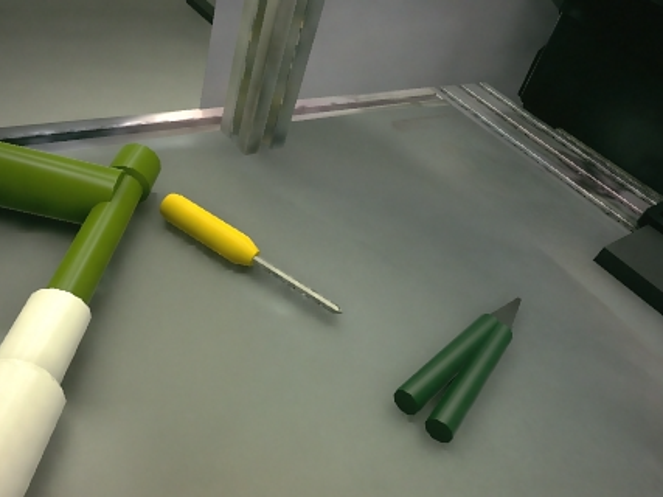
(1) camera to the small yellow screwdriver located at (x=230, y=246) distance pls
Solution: about 24.4 centimeters
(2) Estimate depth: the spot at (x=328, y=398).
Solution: about 21.4 centimeters
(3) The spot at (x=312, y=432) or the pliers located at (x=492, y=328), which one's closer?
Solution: the spot at (x=312, y=432)
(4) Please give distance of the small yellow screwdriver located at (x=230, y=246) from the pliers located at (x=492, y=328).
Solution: about 12.6 centimeters
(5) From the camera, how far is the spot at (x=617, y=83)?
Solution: about 45.2 centimeters
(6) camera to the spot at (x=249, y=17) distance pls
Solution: about 28.4 centimeters
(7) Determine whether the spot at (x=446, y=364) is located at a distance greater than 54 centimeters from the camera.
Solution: nope
